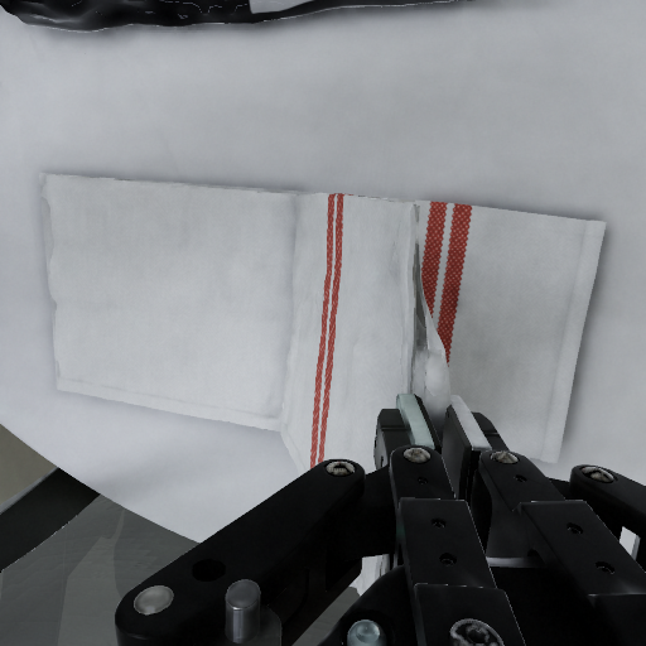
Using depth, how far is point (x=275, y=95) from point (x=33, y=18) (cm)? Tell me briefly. Point (x=33, y=18) lies at a distance from point (x=275, y=95) of about 14.2 cm.
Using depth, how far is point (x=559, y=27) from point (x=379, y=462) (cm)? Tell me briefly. Point (x=379, y=462) lies at a distance from point (x=559, y=27) of about 25.0 cm.
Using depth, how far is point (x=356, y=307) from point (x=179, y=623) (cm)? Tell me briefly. Point (x=179, y=623) lies at a distance from point (x=356, y=307) of about 14.7 cm.
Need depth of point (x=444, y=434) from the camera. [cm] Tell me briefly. Along the camera's viewing axis, point (x=444, y=434) is 15.3 cm out.
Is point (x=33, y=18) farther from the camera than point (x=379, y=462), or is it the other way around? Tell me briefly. For point (x=33, y=18) versus point (x=379, y=462), the deeper object is point (x=33, y=18).
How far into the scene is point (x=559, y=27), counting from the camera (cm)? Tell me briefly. The z-distance from the camera to point (x=559, y=27) is 27.3 cm.
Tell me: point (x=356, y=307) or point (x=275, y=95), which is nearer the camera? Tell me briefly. Comparing point (x=356, y=307) and point (x=275, y=95), the smaller distance from the camera belongs to point (x=356, y=307).
